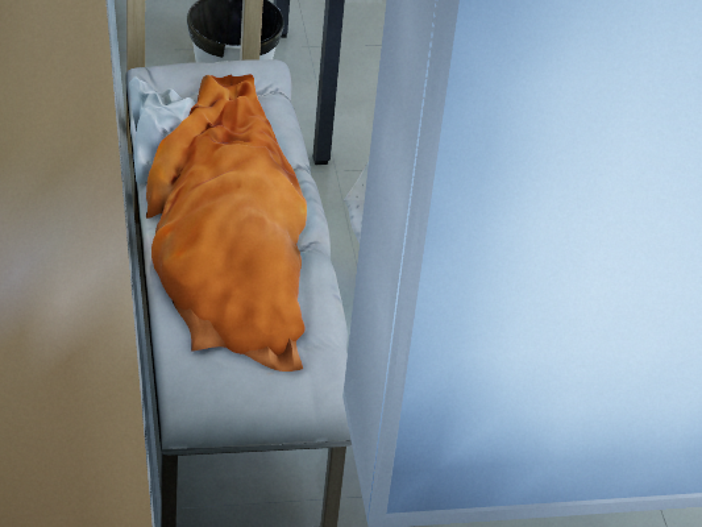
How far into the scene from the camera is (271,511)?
4.28 meters

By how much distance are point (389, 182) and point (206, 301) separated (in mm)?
1003

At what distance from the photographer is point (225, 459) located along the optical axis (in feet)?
14.41

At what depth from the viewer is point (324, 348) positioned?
3979 mm

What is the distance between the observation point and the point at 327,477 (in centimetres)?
404.7

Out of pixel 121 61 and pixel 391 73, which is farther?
pixel 121 61

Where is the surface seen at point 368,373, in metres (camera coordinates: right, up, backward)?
(0.031, -0.202, -3.377)

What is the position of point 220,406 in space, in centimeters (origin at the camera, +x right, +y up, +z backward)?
(-27.1, -29.7, -382.0)

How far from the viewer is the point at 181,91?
181.88 inches

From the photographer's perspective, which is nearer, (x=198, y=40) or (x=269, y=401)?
(x=269, y=401)

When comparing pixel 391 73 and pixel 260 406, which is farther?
pixel 260 406

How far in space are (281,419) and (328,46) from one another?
1.46m

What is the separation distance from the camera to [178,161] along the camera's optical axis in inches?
168.90

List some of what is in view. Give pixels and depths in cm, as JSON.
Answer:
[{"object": "orange cloth", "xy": [254, 210], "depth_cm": 410.6}]

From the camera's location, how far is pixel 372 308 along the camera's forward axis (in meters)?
3.31

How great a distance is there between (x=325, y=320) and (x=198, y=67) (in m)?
0.96

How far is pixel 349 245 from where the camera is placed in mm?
4993

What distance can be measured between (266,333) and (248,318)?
0.06 meters
